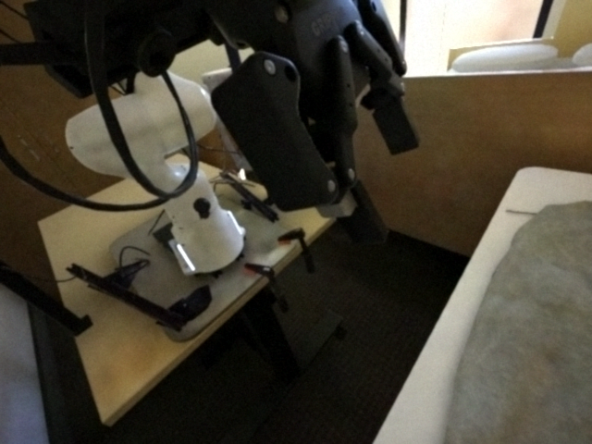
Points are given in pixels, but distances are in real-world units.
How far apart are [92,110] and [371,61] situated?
462 millimetres

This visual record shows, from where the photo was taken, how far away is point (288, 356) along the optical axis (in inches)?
37.90

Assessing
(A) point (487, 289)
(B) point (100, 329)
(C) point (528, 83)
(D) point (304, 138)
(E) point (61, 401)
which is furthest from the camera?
(E) point (61, 401)

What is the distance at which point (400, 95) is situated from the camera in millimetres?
175

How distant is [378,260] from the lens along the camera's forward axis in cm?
156.4

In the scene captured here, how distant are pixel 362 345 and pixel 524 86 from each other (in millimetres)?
1104

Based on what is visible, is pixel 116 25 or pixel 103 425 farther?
pixel 103 425

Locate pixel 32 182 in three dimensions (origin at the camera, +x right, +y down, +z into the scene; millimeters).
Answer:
(-119, -18, 119)

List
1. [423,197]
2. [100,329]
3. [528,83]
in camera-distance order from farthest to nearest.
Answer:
[423,197] → [528,83] → [100,329]

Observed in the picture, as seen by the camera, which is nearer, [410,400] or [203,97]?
[410,400]

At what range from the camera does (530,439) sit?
30.8cm

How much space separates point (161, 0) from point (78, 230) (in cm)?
118.0

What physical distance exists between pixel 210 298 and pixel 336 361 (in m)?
0.819

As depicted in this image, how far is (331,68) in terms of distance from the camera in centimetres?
11.6

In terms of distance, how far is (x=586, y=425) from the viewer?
0.302 m

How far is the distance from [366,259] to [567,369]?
1.249 metres

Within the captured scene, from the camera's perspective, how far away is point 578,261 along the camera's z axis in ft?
1.518

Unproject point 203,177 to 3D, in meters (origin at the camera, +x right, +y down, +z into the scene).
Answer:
(-0.196, -0.095, 0.552)

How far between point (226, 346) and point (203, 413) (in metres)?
0.281

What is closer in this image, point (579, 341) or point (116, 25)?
point (116, 25)

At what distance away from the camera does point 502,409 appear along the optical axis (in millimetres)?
319

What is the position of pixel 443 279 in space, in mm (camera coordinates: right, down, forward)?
(771, 302, 1366)

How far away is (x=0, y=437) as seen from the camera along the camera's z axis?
89.9 cm
